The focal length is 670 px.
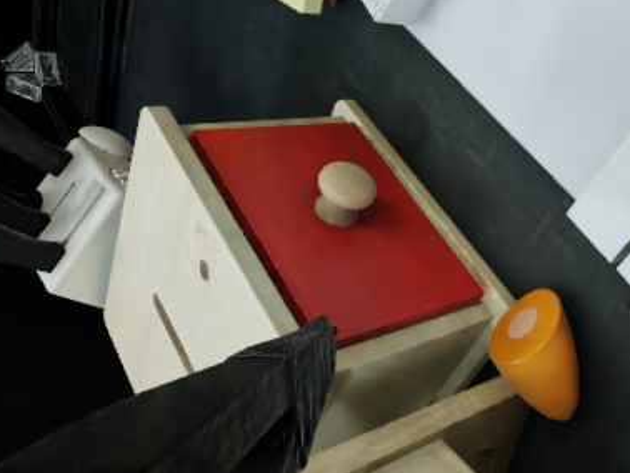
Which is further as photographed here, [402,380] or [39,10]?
[39,10]

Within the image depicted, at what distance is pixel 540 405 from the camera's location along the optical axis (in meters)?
0.246

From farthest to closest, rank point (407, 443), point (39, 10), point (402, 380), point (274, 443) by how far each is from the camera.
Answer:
point (39, 10) > point (402, 380) > point (407, 443) > point (274, 443)

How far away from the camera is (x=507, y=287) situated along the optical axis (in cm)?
28.1

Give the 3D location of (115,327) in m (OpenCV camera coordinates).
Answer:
(-0.101, 0.048, 0.376)

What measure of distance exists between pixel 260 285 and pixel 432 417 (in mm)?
81

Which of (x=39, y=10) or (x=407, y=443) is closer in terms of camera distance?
(x=407, y=443)

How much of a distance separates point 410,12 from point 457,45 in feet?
0.088

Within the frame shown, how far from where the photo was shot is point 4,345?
21.89 inches

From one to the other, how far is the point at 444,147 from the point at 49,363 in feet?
1.265

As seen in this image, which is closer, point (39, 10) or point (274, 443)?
point (274, 443)

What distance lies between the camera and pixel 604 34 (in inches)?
8.54

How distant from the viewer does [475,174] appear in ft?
0.940

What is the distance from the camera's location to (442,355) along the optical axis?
10.99 inches

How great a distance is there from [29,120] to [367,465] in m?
0.657

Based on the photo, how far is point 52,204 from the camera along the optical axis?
0.396 m

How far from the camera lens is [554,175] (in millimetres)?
244

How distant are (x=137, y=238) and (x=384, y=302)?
12.9cm

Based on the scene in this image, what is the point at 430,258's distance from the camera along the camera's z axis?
0.282 meters

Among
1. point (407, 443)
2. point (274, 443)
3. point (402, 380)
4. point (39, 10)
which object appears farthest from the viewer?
point (39, 10)

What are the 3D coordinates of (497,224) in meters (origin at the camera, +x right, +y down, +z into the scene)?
(0.079, -0.005, 0.280)

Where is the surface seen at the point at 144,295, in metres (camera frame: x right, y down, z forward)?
(-0.077, 0.028, 0.330)

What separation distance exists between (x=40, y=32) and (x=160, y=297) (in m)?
0.556
